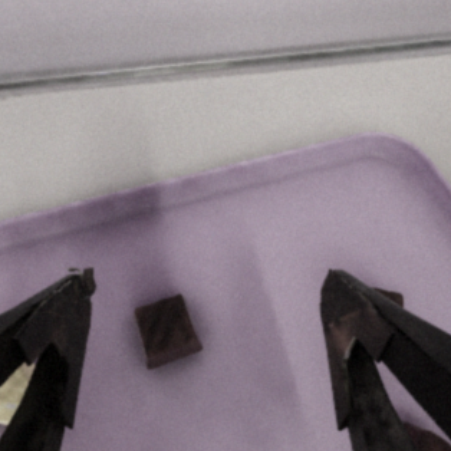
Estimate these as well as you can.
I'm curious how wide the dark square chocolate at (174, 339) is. 2.4 cm
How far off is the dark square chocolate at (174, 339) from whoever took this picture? 14.2 cm
